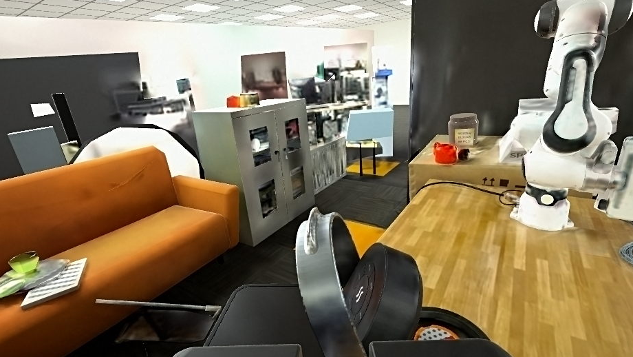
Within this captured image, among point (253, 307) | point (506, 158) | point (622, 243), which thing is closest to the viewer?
point (253, 307)

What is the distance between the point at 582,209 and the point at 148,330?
2005 mm

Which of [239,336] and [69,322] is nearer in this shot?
[239,336]

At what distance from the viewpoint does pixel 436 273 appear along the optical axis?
2.682ft

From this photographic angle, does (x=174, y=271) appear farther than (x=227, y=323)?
Yes

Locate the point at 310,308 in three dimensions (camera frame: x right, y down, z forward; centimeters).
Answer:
(-0.4, 10.2, 23.2)

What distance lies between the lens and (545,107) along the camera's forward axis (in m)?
1.40

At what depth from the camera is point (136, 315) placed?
160.7 centimetres

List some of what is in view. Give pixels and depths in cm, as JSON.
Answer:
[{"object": "striped rectangular slab", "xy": [47, 291], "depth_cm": 138.8}, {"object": "pale green packet", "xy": [14, 282], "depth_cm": 141.3}, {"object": "green cup", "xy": [31, 258], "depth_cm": 150.1}]

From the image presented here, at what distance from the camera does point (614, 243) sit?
86.4cm

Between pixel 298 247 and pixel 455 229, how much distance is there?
93.3cm

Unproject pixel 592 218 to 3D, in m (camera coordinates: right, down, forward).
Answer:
(0.987, 0.144, 1.005)

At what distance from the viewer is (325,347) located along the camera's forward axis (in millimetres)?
239

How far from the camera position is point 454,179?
59.39 inches

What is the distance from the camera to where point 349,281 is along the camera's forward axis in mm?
348

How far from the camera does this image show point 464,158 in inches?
58.19

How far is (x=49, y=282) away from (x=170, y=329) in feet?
1.95

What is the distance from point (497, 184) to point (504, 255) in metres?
0.67
